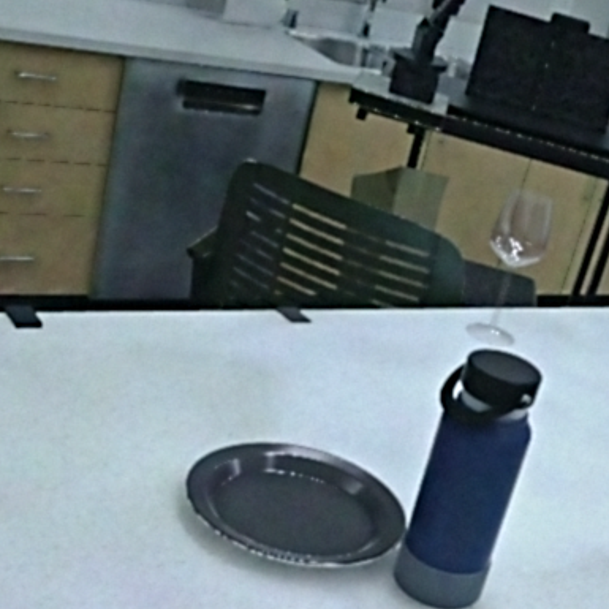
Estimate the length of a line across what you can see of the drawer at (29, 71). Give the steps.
Real span ~ 15.4 cm
Opposite edges: (25, 102), (33, 42)
Span in pixels = sqrt((33 - 25)**2 + (102 - 42)**2) = 61 px
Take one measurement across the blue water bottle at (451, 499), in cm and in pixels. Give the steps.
Real span ~ 8.5 cm
Opposite edges: (419, 489), (505, 517)
Span in pixels = sqrt((505 - 419)**2 + (517 - 489)**2) = 90 px
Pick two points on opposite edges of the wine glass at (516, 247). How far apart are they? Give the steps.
Real span ~ 23.4 cm
Opposite edges: (485, 342), (535, 191)
Span in pixels = sqrt((535 - 485)**2 + (342 - 191)**2) = 159 px
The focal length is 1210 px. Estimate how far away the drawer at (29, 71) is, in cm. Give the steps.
Distance from the camera = focal length * real span / span in pixels = 1210 * 15.4 / 61 = 305.5 cm
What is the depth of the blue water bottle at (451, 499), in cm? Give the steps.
Distance from the camera = focal length * real span / span in pixels = 1210 * 8.5 / 90 = 114.3 cm
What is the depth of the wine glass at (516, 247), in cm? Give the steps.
Distance from the camera = focal length * real span / span in pixels = 1210 * 23.4 / 159 = 178.1 cm
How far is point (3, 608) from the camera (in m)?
1.000
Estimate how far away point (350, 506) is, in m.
1.283
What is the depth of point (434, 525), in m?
1.128
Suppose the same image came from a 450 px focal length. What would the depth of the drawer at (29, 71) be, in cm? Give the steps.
Distance from the camera = focal length * real span / span in pixels = 450 * 15.4 / 61 = 113.6 cm
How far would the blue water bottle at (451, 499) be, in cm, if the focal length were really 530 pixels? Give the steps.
Distance from the camera = focal length * real span / span in pixels = 530 * 8.5 / 90 = 50.1 cm
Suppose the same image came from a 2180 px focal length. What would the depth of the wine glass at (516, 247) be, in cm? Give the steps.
Distance from the camera = focal length * real span / span in pixels = 2180 * 23.4 / 159 = 320.8 cm
